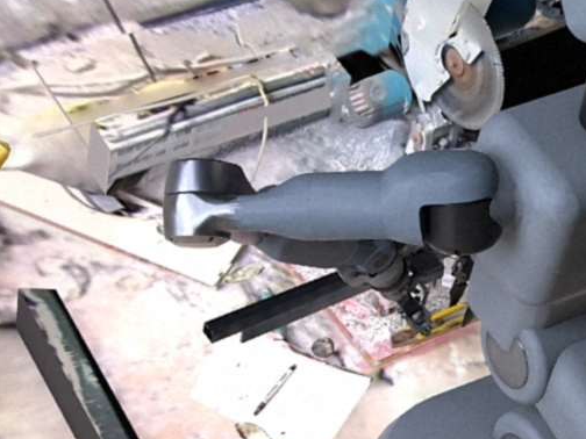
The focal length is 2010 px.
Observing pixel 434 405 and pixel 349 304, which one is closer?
pixel 434 405

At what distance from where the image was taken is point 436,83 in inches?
133.03

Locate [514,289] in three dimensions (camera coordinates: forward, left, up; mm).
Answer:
(2622, -290, -92)

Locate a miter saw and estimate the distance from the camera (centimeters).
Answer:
(469, 84), 334.0 centimeters

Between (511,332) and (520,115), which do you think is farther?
(511,332)

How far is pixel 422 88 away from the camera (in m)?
3.42

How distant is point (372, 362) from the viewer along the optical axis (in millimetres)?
3293

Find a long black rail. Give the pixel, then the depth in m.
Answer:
(216, 332), 3.107 m

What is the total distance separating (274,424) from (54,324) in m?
0.38

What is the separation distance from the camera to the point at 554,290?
2611mm

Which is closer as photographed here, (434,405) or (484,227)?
(484,227)

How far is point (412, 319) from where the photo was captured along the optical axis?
3.08 meters

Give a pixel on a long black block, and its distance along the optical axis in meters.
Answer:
[48, 329], 3.120 meters

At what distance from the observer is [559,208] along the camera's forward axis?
250.2cm

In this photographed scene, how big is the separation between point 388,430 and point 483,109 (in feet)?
2.19

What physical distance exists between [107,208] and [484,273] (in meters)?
0.89

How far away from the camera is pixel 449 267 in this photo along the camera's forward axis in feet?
10.96

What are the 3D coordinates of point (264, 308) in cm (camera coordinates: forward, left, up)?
(315.9, 4.5, -14.0)

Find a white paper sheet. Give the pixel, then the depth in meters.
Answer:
(299, 422), 3.188 meters

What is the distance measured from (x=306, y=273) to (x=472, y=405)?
555 mm

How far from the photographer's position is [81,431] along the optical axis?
3067mm
